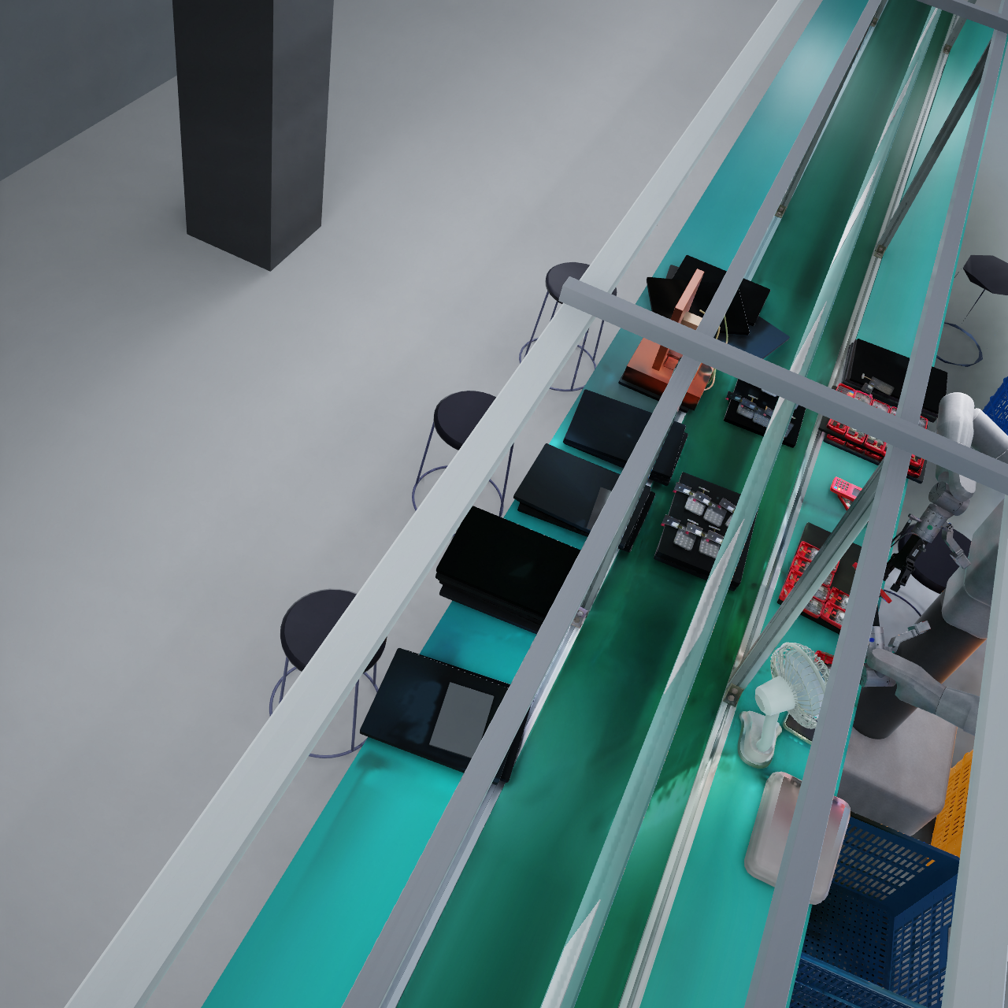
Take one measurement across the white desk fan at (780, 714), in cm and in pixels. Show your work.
Real size ~ 33.4 cm
Edge pixels: (752, 766), (814, 653)
Size in pixels = sqrt((814 - 752)**2 + (766 - 653)**2) = 129 px
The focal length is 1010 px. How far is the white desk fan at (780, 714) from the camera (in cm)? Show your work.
Depth = focal length * real size / size in pixels = 1010 * 33.4 / 129 = 261.5 cm
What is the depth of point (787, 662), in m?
2.462
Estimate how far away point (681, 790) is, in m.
2.457
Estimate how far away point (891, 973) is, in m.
2.996
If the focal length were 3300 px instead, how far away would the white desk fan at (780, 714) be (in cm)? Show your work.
Depth = focal length * real size / size in pixels = 3300 * 33.4 / 129 = 854.4 cm
